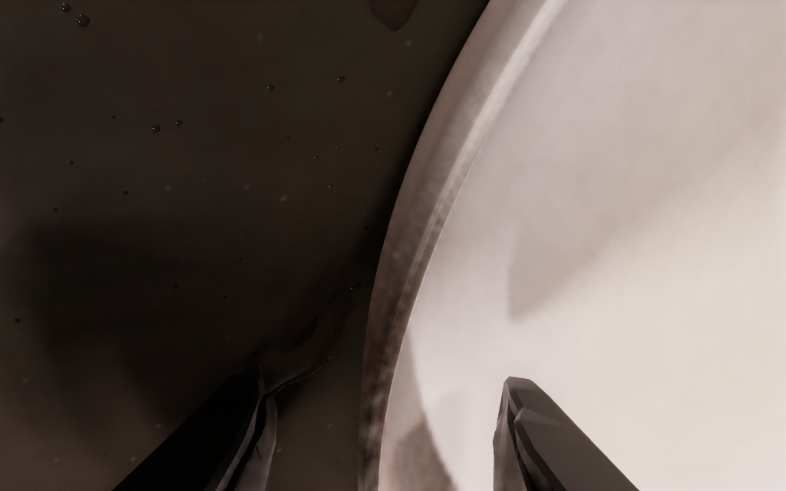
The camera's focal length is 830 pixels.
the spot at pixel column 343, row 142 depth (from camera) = 0.090 meters
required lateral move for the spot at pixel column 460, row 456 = Right
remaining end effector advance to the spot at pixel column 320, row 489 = 0.009 meters
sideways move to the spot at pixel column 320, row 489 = 0.010 meters to the left
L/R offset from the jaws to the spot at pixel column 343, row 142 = 0.004 meters to the left
